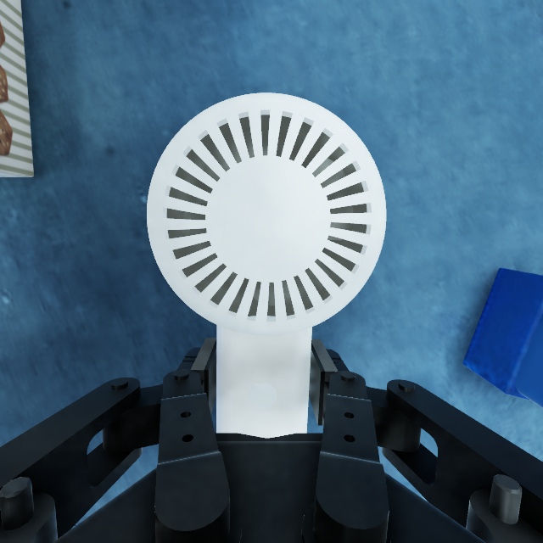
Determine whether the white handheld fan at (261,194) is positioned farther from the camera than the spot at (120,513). Yes
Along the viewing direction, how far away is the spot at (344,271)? 11.9 cm
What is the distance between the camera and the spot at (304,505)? 6.0 cm
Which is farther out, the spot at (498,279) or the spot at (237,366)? The spot at (498,279)
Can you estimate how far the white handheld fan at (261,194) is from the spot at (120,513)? 9.4 cm
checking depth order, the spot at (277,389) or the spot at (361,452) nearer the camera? The spot at (361,452)
